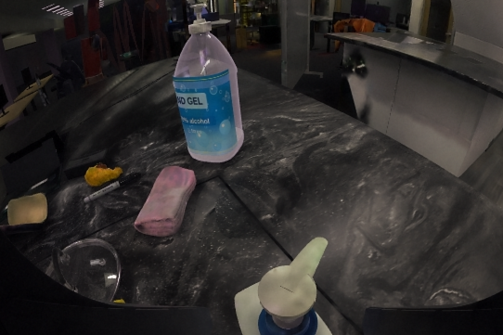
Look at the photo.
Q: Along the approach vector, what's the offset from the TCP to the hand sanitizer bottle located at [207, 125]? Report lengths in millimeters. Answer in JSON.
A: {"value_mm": 387}
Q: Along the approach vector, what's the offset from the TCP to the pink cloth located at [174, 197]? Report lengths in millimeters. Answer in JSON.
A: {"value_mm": 299}
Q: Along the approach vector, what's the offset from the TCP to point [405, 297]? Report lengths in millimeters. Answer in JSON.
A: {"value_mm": 160}
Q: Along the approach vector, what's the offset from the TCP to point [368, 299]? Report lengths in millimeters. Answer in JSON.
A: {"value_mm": 162}
